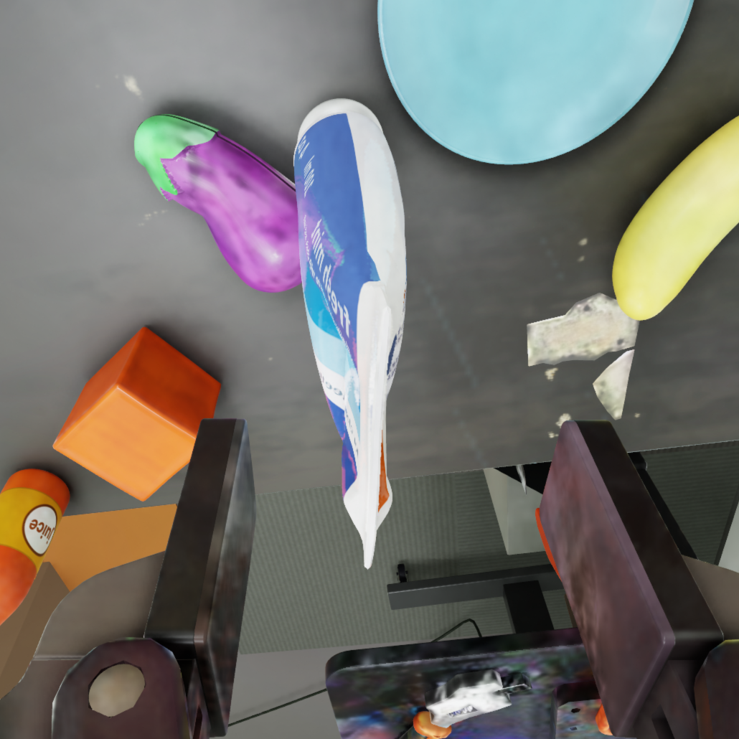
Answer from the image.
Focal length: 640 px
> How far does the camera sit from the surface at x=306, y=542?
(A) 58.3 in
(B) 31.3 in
A
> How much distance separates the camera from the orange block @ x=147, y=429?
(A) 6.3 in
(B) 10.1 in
B
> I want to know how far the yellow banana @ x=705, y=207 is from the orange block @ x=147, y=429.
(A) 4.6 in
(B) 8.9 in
B
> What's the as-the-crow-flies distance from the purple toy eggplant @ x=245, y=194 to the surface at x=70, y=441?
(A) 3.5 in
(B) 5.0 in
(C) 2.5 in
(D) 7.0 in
B
